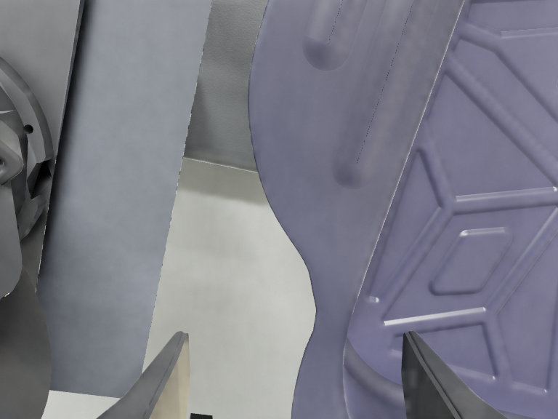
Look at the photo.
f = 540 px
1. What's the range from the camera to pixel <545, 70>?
Roughly 17.8 cm
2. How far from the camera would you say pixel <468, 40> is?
Roughly 17.2 cm
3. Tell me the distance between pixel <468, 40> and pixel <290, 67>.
Roughly 8.9 cm
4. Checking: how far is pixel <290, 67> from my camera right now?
Roughly 11.0 cm
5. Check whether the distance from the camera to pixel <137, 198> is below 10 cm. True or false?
False
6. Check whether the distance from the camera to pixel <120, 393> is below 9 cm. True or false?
False
